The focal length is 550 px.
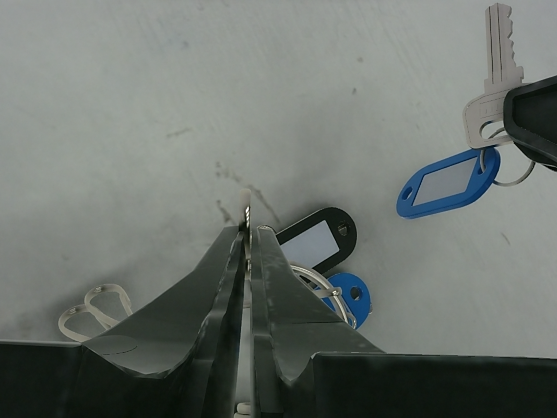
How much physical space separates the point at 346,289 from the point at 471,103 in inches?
3.31

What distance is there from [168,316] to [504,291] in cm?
21.6

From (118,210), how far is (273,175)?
2.49 inches

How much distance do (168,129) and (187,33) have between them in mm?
42

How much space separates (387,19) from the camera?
0.877ft

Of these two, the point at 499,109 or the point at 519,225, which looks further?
the point at 519,225

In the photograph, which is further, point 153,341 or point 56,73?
point 56,73

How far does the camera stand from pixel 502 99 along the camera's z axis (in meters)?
0.172

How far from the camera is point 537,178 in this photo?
28.9 cm

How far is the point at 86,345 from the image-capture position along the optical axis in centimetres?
7.1

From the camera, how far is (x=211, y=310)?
3.52 inches

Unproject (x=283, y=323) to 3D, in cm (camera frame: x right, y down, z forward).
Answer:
(0.1, 1.8, 8.5)

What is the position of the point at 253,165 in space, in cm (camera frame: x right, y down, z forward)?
(-1.0, -1.7, 21.9)

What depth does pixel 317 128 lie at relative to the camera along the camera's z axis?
0.774 feet

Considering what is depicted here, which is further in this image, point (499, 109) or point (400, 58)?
point (400, 58)

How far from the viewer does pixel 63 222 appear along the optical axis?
0.183 m

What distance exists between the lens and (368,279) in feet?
0.756
